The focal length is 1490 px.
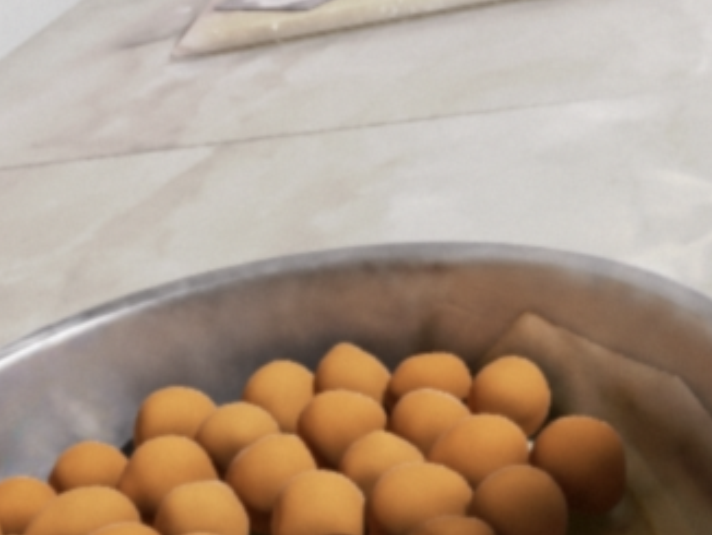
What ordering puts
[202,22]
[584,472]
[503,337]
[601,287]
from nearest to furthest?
1. [584,472]
2. [601,287]
3. [503,337]
4. [202,22]

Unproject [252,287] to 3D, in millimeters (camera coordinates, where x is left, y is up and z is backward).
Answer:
(34, -6, -483)

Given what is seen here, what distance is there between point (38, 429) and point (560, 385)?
0.163 m

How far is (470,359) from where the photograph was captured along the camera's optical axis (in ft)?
1.562

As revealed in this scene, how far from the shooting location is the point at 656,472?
0.423 meters

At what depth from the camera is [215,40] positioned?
3.087ft

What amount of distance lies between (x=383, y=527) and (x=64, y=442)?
0.424 ft

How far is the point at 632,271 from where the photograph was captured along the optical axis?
0.427 meters

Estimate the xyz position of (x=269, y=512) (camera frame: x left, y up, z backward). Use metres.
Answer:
(0.024, -0.068, -0.418)

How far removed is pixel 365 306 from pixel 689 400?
0.379 feet

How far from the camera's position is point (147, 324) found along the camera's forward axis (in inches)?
18.90

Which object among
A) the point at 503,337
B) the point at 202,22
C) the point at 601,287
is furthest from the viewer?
the point at 202,22

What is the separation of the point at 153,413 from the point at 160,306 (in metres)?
0.038

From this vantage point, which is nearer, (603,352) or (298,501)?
(298,501)

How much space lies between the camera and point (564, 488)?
1.312ft

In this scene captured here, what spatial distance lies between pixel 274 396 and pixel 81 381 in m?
0.062

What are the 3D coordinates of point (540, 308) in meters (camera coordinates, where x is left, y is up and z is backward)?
(-0.056, -0.013, -0.454)

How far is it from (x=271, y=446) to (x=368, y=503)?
3.3 cm

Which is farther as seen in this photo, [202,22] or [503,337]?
[202,22]

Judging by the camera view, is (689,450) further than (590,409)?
No

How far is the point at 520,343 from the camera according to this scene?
463 mm

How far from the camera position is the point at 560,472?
40.0cm

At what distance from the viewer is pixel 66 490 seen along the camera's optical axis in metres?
0.441
